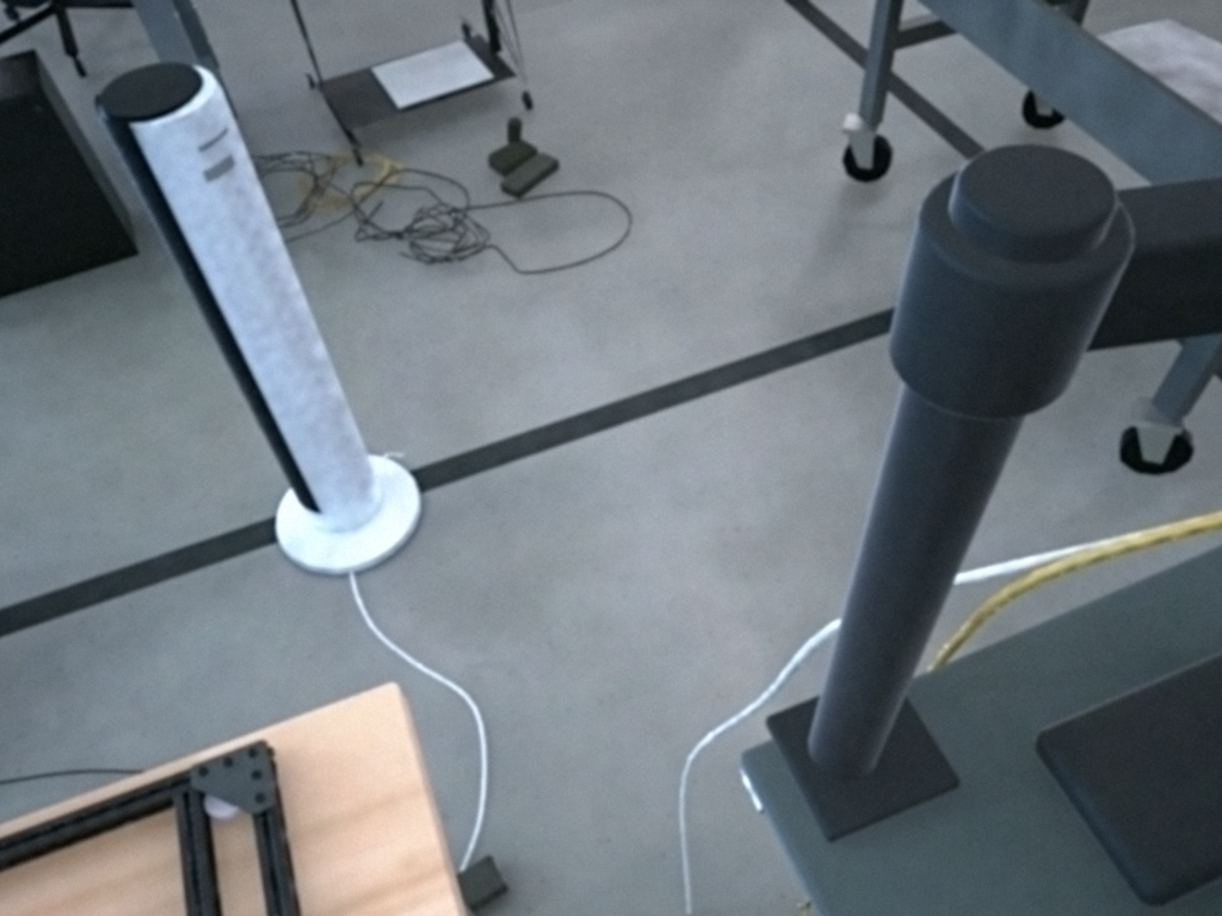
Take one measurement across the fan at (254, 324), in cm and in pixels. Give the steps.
Physical span ≈ 93.7 cm
Endpoints: (129, 70), (373, 564)
Span in pixels = √((373 - 129)² + (564 - 70)²) = 551 px
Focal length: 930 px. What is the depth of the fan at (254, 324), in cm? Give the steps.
Depth = focal length × physical span / span in pixels = 930 × 93.7 / 551 = 158.2 cm
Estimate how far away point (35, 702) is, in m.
1.73
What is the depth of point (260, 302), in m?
1.44
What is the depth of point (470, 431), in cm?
206.3
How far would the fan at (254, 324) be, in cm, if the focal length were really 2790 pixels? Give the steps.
Depth = focal length × physical span / span in pixels = 2790 × 93.7 / 551 = 474.5 cm
